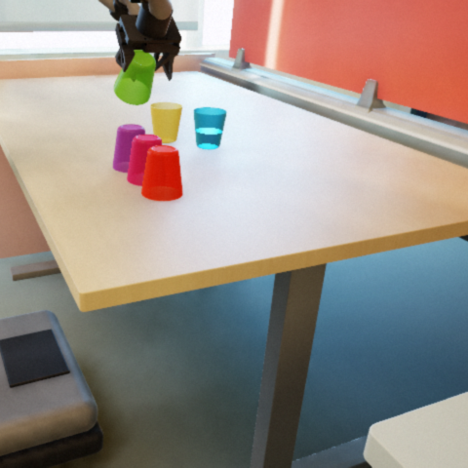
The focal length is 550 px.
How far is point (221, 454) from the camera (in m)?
1.413
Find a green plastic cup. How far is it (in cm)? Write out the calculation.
Location: (136, 80)
Edge pixels: (120, 71), (152, 82)
Span in the image = √((152 - 120)² + (82 - 71)²) = 34 px
Physical span ≈ 6.7 cm
Distance from the camera = focal length · physical span / span in the image = 550 · 6.7 / 34 = 108.4 cm
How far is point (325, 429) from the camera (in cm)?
150.2
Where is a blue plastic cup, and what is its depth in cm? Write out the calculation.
Location: (214, 124)
Edge pixels: (195, 128), (223, 128)
Span in the image = 223 - 195 = 28 px
Physical span ≈ 6.4 cm
Distance from the camera = focal length · physical span / span in the image = 550 · 6.4 / 28 = 125.7 cm
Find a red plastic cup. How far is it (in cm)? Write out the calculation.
Location: (157, 183)
Edge pixels: (162, 145), (162, 200)
Span in the image = 200 - 145 = 55 px
Physical span ≈ 10.0 cm
Distance from the camera = focal length · physical span / span in the image = 550 · 10.0 / 55 = 100.0 cm
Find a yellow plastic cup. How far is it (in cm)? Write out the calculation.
Location: (170, 118)
Edge pixels: (152, 122), (179, 122)
Span in the image = 179 - 152 = 27 px
Physical span ≈ 6.4 cm
Distance from the camera = focal length · physical span / span in the image = 550 · 6.4 / 27 = 130.4 cm
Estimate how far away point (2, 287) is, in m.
2.130
